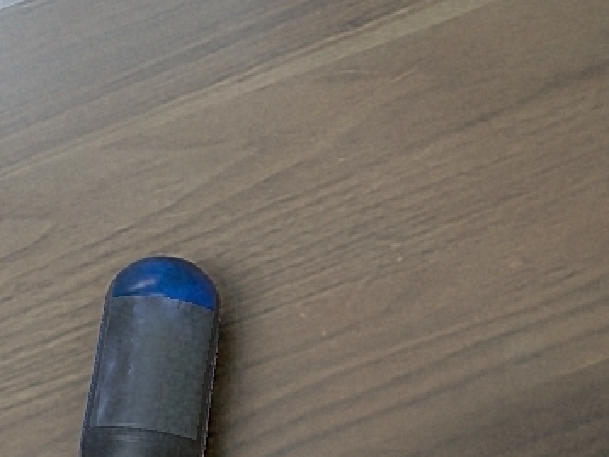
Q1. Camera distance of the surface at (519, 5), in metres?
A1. The camera is 0.323 metres from the surface at (519, 5).

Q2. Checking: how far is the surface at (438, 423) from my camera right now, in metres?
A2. Depth: 0.268 metres.

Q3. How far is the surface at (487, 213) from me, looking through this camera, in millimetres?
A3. The camera is 293 millimetres from the surface at (487, 213).

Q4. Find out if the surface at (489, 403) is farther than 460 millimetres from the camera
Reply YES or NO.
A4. NO

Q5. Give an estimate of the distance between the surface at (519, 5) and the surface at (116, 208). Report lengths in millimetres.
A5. Approximately 148 millimetres.

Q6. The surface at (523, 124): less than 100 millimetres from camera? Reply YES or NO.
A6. NO

